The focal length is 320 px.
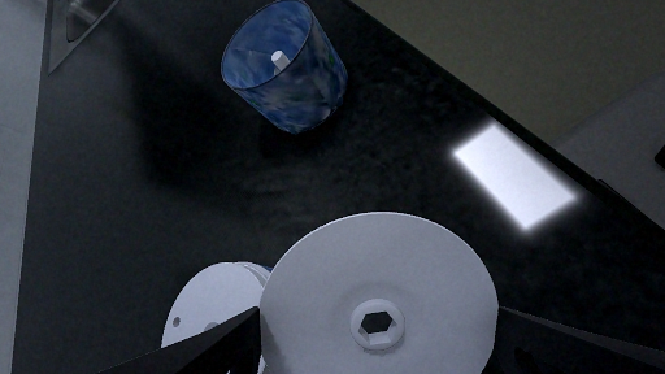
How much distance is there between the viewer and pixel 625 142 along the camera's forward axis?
0.686 m

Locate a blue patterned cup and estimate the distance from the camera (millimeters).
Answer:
(303, 91), 251 millimeters

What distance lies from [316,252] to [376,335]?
0.135 ft

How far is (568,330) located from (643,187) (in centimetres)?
79.3

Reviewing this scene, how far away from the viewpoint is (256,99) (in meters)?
0.252

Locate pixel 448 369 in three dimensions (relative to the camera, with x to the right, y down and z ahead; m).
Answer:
(0.042, 0.066, 0.117)

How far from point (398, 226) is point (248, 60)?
0.250 meters

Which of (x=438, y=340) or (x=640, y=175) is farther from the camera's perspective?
(x=640, y=175)

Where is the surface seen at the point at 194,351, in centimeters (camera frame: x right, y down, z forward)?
(-2.9, 3.4, 6.8)

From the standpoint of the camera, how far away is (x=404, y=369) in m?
0.117

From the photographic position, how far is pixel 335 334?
4.55 inches

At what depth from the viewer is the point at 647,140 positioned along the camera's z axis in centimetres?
66.9

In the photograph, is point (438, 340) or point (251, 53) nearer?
point (438, 340)

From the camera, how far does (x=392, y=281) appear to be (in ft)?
0.363

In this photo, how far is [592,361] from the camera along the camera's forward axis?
0.073 meters

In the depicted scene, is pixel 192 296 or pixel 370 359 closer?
pixel 370 359

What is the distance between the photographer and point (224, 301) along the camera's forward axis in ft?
0.617

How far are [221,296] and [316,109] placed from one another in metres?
0.161
